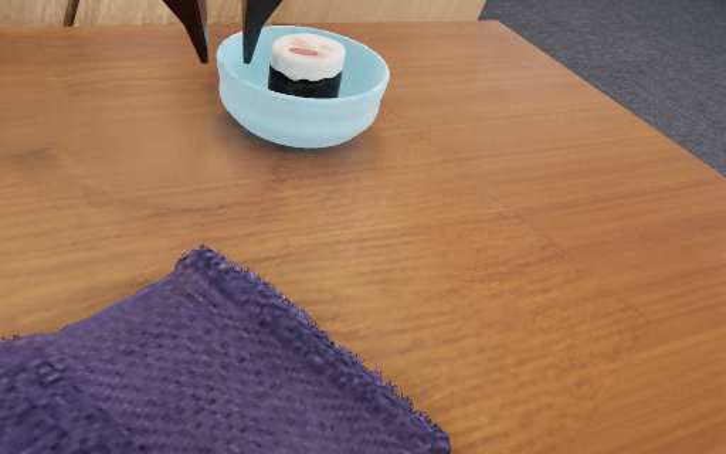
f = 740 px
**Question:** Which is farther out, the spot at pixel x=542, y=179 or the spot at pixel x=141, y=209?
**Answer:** the spot at pixel x=542, y=179

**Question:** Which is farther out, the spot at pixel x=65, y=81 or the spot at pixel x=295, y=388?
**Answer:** the spot at pixel x=65, y=81

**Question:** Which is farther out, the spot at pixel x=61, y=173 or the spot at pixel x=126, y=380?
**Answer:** the spot at pixel x=61, y=173

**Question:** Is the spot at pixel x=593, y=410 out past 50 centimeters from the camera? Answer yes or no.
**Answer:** no

